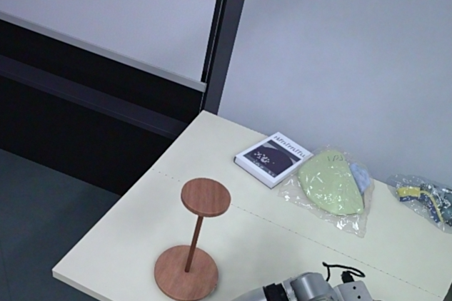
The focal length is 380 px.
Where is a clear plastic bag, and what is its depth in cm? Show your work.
Pixel: (440, 202)
Edges: (422, 216), (445, 184)
Apparent size = √((445 - 422)² + (216 - 184)²) = 39 px
True size ≈ 13.0 cm
Distance = focal length · true size / apparent size = 380 · 13.0 / 39 = 126.7 cm
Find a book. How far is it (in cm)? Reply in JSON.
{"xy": [268, 157], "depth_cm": 121.9}
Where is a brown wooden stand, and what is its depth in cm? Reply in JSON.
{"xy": [192, 278], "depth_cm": 83.7}
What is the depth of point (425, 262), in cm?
106.0
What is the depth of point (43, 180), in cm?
200.0
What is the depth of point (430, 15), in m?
1.06
